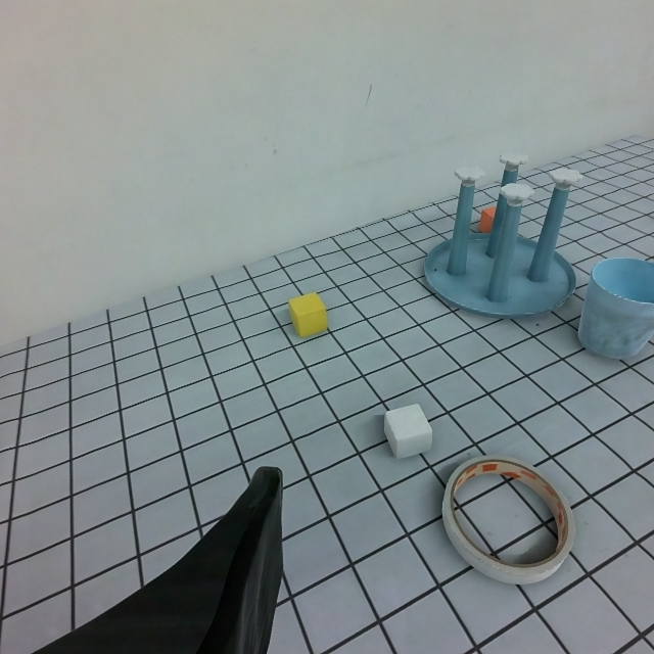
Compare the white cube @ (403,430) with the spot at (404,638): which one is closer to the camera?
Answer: The spot at (404,638) is nearer.
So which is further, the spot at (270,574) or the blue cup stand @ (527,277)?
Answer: The blue cup stand @ (527,277) lies farther out.
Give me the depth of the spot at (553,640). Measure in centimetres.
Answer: Close to 27.4 cm.
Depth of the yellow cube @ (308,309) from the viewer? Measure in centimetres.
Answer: Close to 49.0 cm.
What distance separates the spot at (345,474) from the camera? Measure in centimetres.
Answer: I'd say 37.0 cm.
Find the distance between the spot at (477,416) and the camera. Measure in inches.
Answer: It's 15.9 in away.
